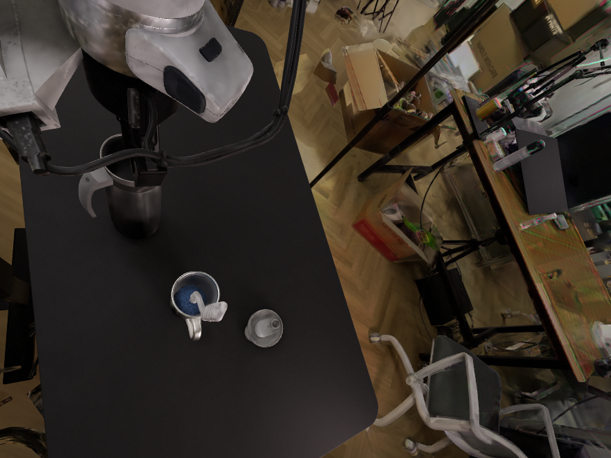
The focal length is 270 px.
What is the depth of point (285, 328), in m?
0.672
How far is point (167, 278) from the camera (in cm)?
58.5
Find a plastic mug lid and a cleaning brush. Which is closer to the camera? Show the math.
Plastic mug lid: at (268, 326), depth: about 64.1 cm
Cleaning brush: at (191, 305), depth: about 50.0 cm
Compare the depths: 50.0 < 64.1
Closer: cleaning brush
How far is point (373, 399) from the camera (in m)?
0.723
